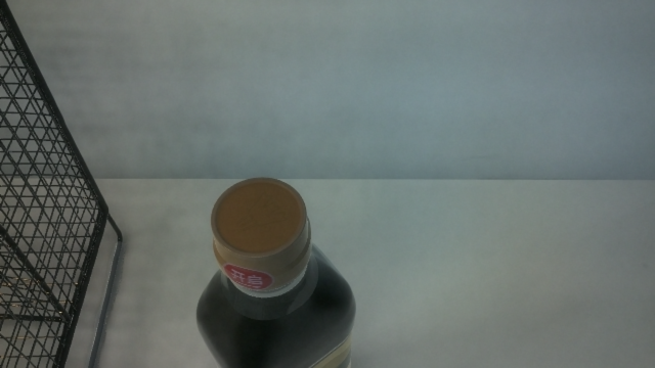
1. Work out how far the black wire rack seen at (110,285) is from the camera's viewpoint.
455 millimeters
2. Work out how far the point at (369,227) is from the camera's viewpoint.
487 millimeters
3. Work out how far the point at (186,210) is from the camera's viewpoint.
499 millimeters
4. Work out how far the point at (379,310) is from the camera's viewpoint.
445 millimeters
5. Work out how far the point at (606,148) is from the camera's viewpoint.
481 millimeters
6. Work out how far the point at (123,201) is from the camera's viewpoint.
505 millimeters
